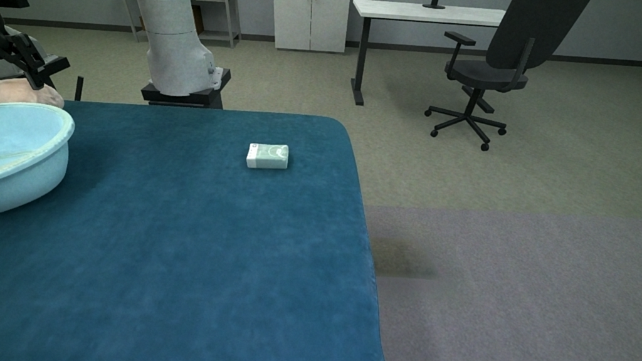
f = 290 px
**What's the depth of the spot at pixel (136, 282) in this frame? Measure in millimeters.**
356 mm

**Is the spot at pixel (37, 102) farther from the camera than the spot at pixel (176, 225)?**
yes

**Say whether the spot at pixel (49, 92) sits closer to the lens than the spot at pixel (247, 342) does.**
no

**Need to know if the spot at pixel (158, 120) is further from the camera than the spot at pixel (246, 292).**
yes

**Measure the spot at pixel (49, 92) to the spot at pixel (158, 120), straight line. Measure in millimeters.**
216 mm

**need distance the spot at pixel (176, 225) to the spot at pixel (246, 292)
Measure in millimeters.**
160 mm

